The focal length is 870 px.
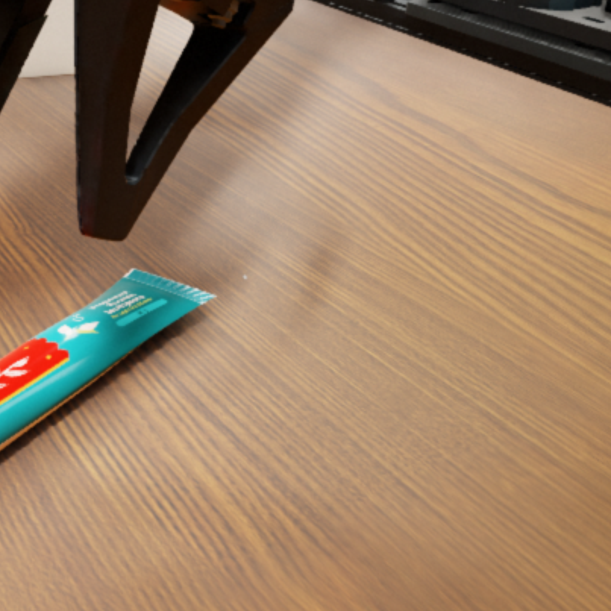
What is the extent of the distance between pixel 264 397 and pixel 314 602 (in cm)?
8.0

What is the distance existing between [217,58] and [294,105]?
29.2 centimetres

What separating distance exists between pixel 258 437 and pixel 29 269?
0.435ft

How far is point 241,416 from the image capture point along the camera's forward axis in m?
0.264

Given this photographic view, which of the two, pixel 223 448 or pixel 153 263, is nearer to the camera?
pixel 223 448

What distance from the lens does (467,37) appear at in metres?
0.619

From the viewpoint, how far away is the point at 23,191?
39.5cm

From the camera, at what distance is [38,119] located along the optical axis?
47.7 centimetres

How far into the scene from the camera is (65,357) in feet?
0.838

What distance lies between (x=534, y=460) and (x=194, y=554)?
0.102 m

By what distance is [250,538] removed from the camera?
0.221 m

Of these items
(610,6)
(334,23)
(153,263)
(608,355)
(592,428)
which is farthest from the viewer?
(334,23)

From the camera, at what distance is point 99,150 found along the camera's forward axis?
8.09 inches

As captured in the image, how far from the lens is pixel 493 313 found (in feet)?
1.062

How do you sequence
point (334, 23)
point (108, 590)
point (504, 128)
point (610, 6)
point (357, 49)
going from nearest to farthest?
point (108, 590), point (504, 128), point (610, 6), point (357, 49), point (334, 23)

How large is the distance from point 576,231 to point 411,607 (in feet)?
0.748

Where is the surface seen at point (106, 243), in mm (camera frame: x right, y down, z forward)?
(-81, -25, 356)

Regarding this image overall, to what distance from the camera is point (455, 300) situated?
1.082 ft

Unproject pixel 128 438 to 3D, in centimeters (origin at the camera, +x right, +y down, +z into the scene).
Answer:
(-5.2, 3.9, 25.2)

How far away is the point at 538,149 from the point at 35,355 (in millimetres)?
314

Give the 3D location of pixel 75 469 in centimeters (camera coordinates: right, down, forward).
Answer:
(-6.4, 4.5, 24.0)

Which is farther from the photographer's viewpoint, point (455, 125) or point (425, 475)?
point (455, 125)

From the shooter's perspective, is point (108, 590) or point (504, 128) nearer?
point (108, 590)
